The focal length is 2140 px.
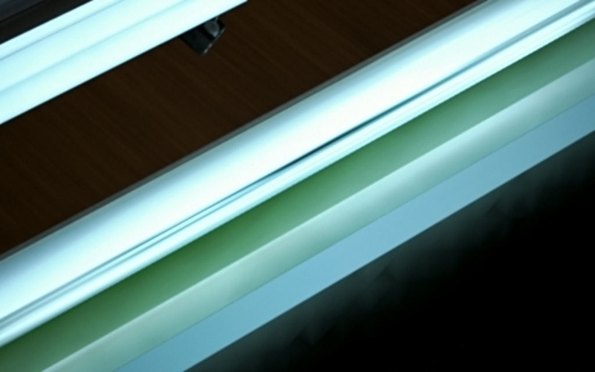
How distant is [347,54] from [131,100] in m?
0.365

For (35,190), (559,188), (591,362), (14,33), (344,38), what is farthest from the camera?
(344,38)

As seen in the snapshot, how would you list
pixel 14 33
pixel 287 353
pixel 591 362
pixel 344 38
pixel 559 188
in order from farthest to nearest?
pixel 344 38
pixel 591 362
pixel 559 188
pixel 287 353
pixel 14 33

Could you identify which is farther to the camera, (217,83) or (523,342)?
(217,83)

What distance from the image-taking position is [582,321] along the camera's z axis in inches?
77.29

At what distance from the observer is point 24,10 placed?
1.454m

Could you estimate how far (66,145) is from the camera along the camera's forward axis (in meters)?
3.384

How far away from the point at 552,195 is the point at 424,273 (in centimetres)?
14.3

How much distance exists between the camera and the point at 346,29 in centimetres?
356.8

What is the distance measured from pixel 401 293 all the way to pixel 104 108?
68.81 inches

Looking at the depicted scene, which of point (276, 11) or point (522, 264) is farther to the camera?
point (276, 11)

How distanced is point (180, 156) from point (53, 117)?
237 millimetres

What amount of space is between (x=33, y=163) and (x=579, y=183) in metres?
1.650

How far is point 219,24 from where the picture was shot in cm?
162.8

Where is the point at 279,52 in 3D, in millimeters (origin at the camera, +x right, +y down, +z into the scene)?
(-29, -221, 3531)

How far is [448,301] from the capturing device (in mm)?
1808

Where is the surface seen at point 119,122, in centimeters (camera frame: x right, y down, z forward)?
(-28.4, -10.2, 341.8)

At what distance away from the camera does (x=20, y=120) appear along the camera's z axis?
3436 mm

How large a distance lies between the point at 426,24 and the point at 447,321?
1.787 m

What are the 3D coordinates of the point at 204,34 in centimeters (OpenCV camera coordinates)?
(-7.1, -11.5, 161.6)

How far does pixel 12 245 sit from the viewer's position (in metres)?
3.215

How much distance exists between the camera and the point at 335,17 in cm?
359.5

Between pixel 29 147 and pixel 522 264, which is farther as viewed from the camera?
pixel 29 147
